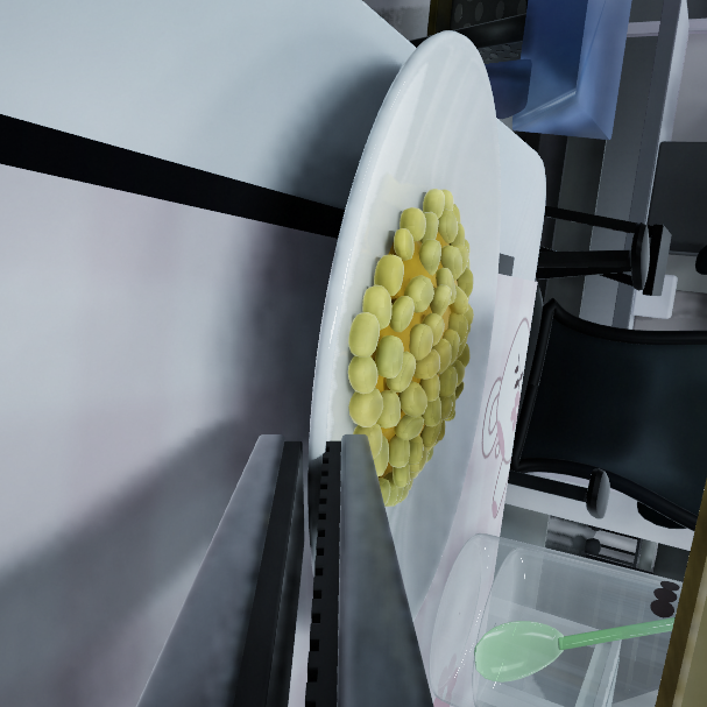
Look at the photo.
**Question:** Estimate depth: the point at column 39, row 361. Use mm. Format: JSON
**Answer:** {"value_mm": 98}

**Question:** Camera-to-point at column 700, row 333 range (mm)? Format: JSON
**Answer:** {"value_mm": 1814}

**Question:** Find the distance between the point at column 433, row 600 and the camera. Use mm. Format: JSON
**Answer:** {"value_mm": 285}

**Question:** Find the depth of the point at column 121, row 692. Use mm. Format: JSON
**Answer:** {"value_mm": 124}

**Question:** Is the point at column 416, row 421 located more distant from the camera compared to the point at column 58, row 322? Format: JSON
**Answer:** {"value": true}

